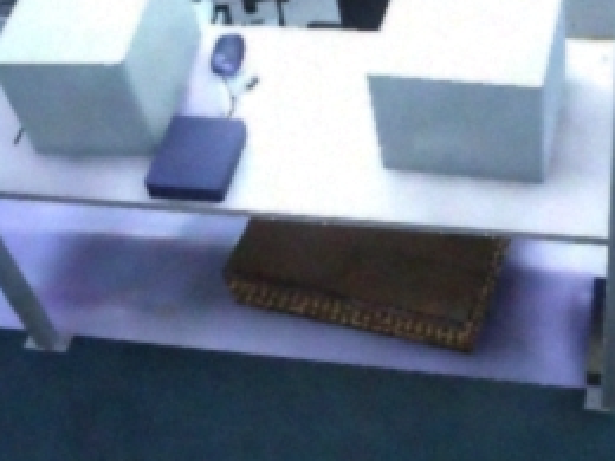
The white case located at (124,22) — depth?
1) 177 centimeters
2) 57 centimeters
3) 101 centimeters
1
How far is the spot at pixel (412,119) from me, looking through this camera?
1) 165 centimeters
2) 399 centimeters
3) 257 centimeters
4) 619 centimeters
1
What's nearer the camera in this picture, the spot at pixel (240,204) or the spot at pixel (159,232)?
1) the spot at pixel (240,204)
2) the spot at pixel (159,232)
1
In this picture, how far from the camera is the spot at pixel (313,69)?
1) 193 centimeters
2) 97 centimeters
1
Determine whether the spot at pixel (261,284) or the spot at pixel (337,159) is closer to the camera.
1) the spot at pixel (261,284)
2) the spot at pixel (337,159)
2
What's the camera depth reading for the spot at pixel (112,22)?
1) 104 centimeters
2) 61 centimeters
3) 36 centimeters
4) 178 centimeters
4
